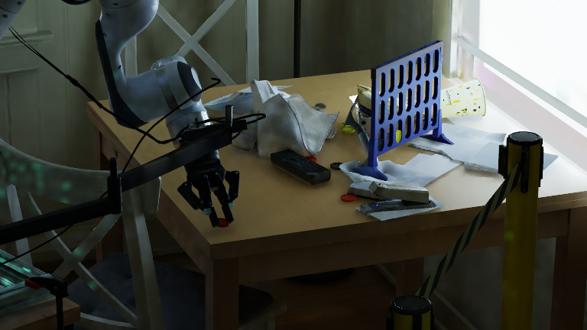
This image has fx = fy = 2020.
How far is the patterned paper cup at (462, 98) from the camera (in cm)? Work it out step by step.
Real size ≈ 7.6 cm
Edge pixels: (462, 83), (463, 115)
Size in pixels = √((463 − 462)² + (115 − 83)²) = 32 px
Depth = focal length × real size ÷ size in pixels = 2020 × 7.6 ÷ 32 = 479.8 cm
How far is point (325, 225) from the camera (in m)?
4.113
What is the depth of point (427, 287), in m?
3.268
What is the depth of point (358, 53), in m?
5.679
